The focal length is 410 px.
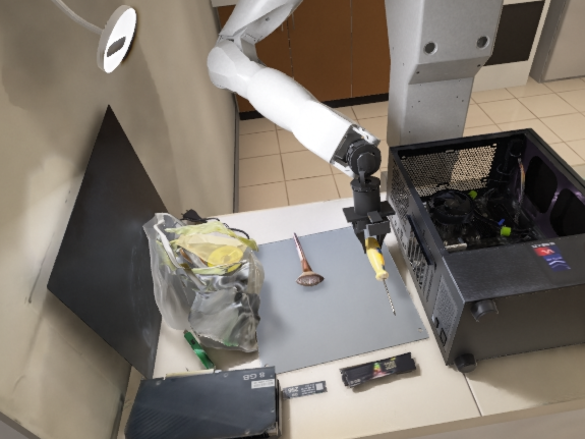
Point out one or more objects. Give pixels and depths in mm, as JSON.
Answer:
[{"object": "black graphics card", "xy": [234, 420], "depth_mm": 673}, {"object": "black ram stick", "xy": [371, 370], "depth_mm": 746}, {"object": "dark side panel", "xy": [100, 285], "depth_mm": 686}, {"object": "small black ssd stick", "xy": [299, 388], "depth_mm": 748}, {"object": "black pc case", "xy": [570, 229], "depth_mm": 879}]

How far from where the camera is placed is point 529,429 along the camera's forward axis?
37.82 inches

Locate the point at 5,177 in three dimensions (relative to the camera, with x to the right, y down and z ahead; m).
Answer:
(-0.370, -0.054, 0.555)

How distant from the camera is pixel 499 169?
3.313 feet

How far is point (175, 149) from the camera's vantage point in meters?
1.382

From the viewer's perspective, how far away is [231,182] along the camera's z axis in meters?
2.497

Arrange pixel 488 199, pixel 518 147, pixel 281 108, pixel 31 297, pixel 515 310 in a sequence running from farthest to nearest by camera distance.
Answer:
pixel 488 199
pixel 518 147
pixel 281 108
pixel 515 310
pixel 31 297

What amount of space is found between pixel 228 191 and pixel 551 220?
1.704 metres

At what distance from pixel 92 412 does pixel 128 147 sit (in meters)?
0.522

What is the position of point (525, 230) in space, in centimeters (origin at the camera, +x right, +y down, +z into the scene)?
(52.8, 2.5, 90.2)

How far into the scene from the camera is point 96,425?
67.0 centimetres

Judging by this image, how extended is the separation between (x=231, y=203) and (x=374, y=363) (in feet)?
5.687

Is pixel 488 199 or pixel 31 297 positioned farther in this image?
pixel 488 199

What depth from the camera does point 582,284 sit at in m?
0.612

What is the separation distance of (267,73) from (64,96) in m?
0.397

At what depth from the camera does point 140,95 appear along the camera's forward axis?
112.5 centimetres

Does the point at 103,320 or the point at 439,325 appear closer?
the point at 103,320

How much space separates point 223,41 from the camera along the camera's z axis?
99.3 centimetres
